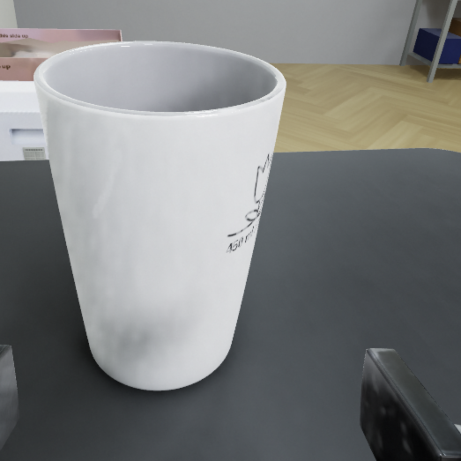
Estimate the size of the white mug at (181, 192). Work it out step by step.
Actual size ≈ 14.1 cm
Endpoints: (152, 41), (215, 369)
Apparent size = √((215 - 152)² + (369 - 41)²) = 334 px
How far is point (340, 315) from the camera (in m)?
0.248
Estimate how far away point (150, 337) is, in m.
0.181
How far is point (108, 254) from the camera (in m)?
0.160
